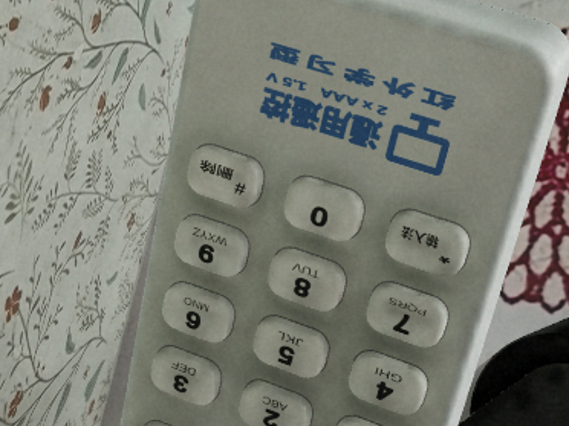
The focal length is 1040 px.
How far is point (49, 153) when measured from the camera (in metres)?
0.493

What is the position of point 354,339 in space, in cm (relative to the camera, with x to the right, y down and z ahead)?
(0.9, 1.7, 14.1)

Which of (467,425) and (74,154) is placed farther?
(74,154)

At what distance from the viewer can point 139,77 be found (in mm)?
601

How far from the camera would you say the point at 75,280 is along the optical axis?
23.37 inches

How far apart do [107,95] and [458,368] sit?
0.440 metres

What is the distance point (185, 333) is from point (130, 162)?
493mm

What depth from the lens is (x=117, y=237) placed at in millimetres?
653

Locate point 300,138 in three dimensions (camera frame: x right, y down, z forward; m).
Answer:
(0.002, -0.010, 0.136)

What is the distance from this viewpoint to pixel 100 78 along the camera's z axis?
0.533m

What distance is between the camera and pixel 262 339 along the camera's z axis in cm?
14.4

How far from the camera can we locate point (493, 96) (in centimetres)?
12.6

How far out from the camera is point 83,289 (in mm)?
614

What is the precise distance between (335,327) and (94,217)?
46.6 centimetres

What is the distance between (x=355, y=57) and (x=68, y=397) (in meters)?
0.556

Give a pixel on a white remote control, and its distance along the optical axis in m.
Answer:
[358, 300], 0.139 m
